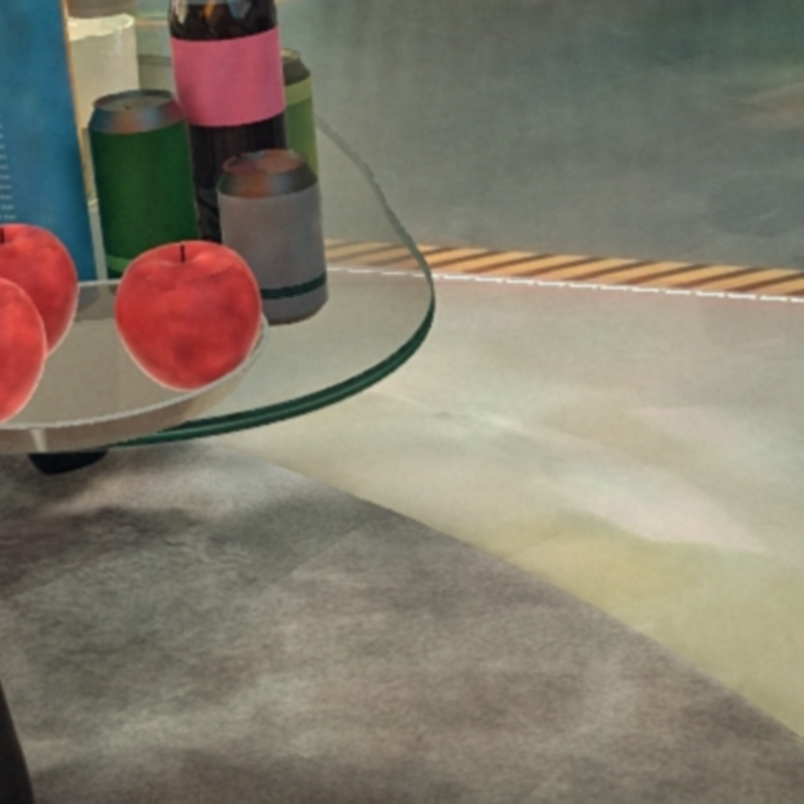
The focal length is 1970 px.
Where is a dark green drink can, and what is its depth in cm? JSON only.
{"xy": [130, 174], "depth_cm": 113.0}
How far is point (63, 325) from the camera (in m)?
1.076
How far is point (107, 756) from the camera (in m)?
1.431
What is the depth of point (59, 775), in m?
1.414
